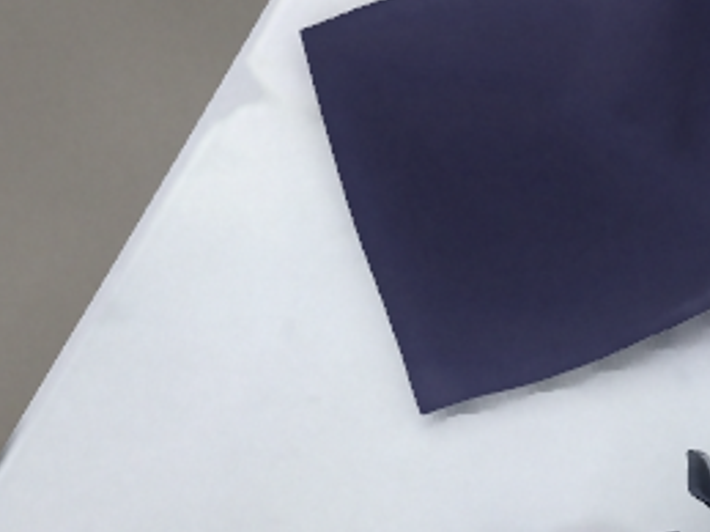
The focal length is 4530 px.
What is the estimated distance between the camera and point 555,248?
1.268 m

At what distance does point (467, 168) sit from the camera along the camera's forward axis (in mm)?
1283

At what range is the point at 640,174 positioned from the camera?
1277 millimetres

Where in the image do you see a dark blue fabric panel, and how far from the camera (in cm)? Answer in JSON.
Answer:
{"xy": [672, 193], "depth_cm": 127.2}

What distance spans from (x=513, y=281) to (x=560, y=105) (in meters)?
0.059

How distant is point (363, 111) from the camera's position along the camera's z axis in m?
1.293

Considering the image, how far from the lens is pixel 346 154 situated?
1287mm

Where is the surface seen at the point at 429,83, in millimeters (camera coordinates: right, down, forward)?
(21, -52, 1297)

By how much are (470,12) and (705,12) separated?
6.8 cm

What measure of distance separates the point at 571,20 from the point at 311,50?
0.249 ft

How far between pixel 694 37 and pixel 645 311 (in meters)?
0.093

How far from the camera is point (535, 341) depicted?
1255mm

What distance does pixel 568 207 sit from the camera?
127.4 centimetres

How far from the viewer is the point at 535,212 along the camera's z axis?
50.16 inches

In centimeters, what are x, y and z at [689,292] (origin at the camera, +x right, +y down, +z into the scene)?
(9.3, 0.7, 125.6)
